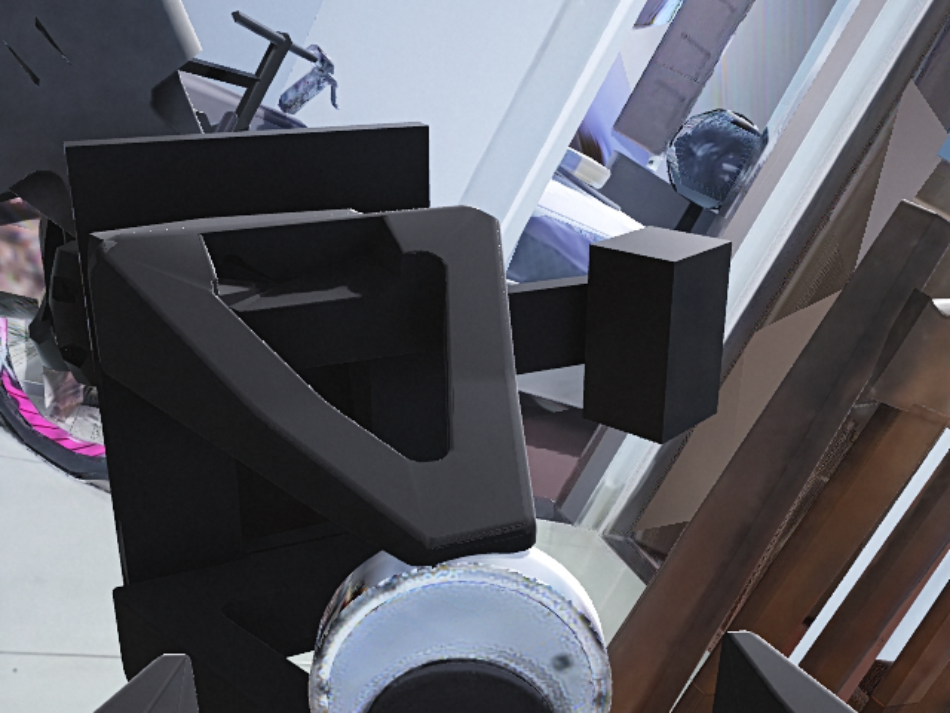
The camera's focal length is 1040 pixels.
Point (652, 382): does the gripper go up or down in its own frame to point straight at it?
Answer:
It's down.
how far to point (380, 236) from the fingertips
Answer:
About 8.3 cm from point (380, 236).
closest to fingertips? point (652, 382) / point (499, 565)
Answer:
Point (499, 565) is nearer.
